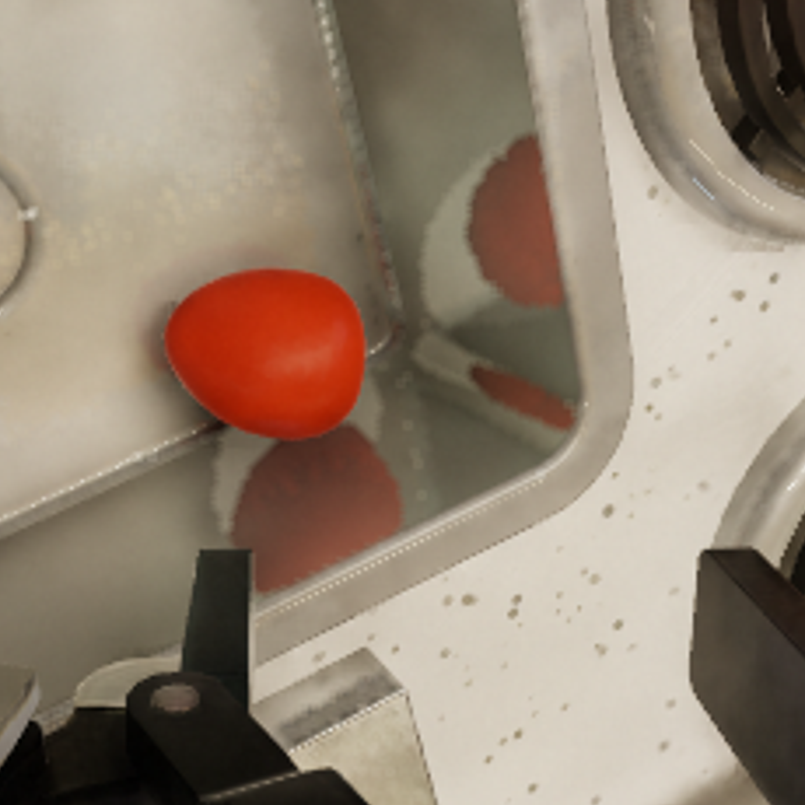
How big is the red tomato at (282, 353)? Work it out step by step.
Physical size ≈ 4.6 cm
Opposite edges: (168, 353), (363, 353)
Size in the image = 363 - 168 = 195 px
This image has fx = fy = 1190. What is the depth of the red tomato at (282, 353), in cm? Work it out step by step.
Distance from the camera = focal length * physical size / size in the image = 1190 * 4.6 / 195 = 28.1 cm
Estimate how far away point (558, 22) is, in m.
0.232
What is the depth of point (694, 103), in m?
0.239
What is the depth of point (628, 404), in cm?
27.3
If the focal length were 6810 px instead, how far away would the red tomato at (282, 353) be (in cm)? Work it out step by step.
Distance from the camera = focal length * physical size / size in the image = 6810 * 4.6 / 195 = 160.6 cm
